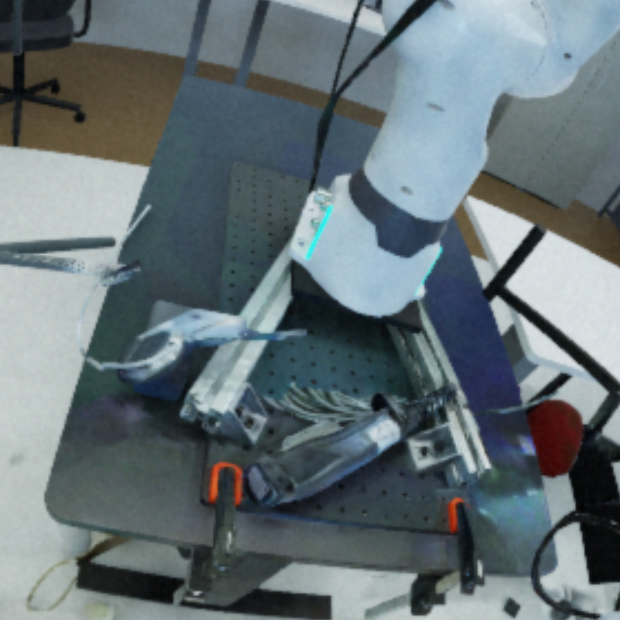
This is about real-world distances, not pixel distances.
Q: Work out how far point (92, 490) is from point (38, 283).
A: 124.0 centimeters
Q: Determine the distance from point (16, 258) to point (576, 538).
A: 190.6 centimeters
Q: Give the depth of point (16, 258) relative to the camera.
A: 38.4 centimeters
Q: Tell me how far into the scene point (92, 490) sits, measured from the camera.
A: 39.6 centimeters
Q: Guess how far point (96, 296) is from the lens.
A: 146.8 centimeters
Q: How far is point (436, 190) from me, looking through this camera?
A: 48.5 centimeters
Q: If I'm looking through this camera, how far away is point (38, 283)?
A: 142.1 centimeters
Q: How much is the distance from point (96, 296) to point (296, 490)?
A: 125.0 centimeters
